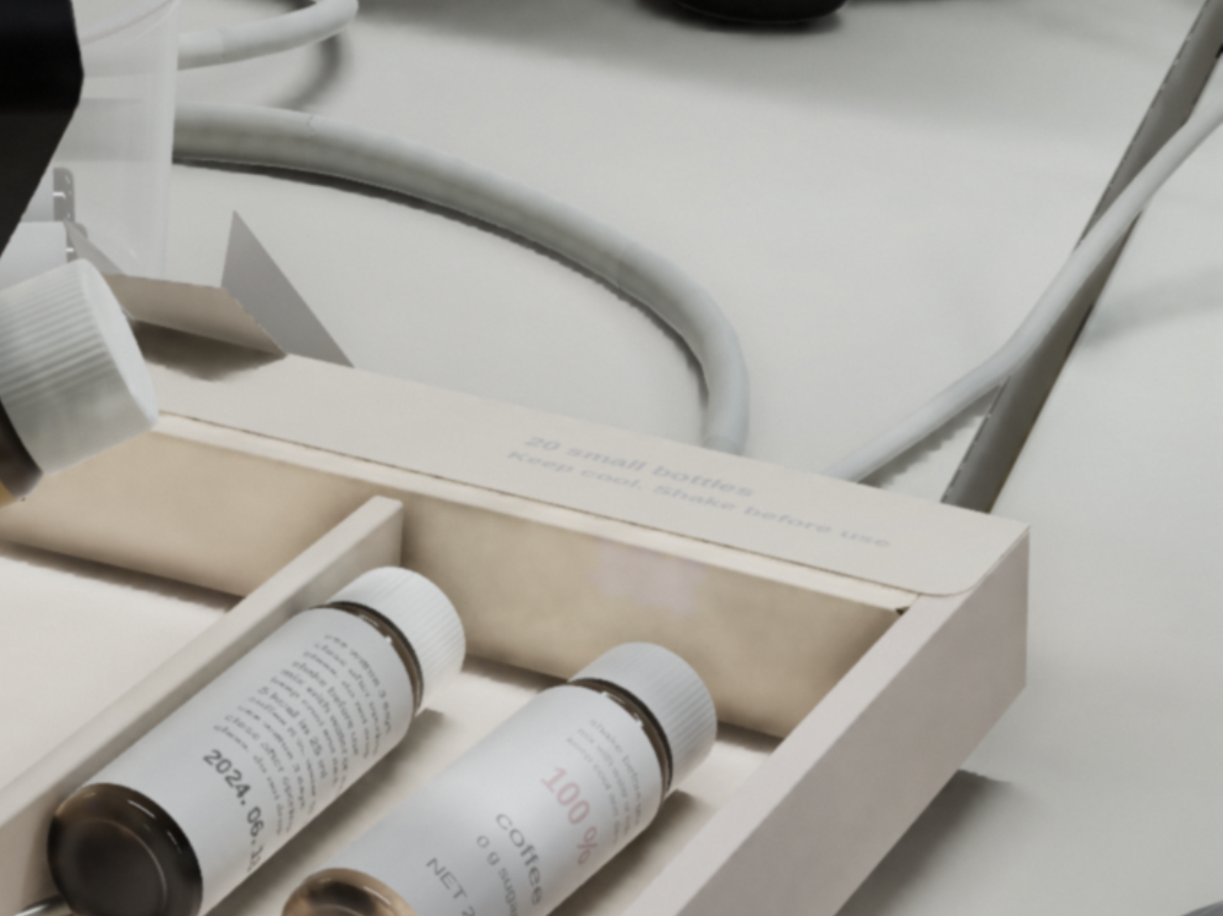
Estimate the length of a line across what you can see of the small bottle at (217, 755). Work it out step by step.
True span ≈ 2.4 cm
Edge pixels: (176, 709), (290, 837)
Span in the image = sqrt((290 - 176)^2 + (837 - 709)^2) = 171 px
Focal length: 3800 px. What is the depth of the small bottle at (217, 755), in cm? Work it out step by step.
Depth = focal length * true span / span in the image = 3800 * 2.4 / 171 = 53.3 cm
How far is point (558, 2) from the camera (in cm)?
84.2
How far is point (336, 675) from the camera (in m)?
0.536
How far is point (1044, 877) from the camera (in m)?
0.558
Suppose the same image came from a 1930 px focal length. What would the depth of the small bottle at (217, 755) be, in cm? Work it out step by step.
Depth = focal length * true span / span in the image = 1930 * 2.4 / 171 = 27.1 cm
